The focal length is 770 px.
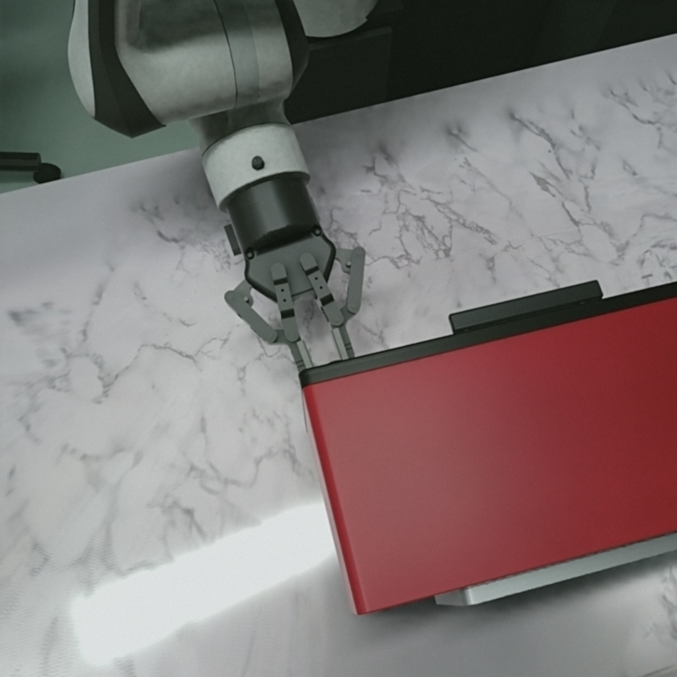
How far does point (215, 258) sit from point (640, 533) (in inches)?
19.39

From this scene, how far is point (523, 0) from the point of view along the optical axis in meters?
1.134

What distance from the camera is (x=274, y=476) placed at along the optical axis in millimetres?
736

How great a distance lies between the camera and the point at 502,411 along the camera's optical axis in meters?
0.564

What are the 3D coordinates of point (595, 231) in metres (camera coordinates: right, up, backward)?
(0.278, 0.116, -0.830)

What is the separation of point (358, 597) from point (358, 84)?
69.2 centimetres

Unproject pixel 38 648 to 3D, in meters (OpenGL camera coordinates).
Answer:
(-0.268, -0.276, -0.682)

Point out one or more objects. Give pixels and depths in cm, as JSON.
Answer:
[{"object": "red oven", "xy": [445, 434], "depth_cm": 55.8}]

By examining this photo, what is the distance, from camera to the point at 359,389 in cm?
56.8

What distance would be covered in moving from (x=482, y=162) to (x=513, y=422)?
39.5cm

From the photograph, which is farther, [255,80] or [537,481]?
[255,80]

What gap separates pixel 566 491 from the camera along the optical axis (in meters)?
0.546

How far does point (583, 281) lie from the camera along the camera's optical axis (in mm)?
810

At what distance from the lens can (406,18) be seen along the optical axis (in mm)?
1101

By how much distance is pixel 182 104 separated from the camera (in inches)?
22.96

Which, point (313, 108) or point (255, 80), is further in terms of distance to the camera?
point (313, 108)

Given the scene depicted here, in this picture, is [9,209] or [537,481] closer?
[537,481]

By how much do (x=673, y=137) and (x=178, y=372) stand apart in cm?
61.1
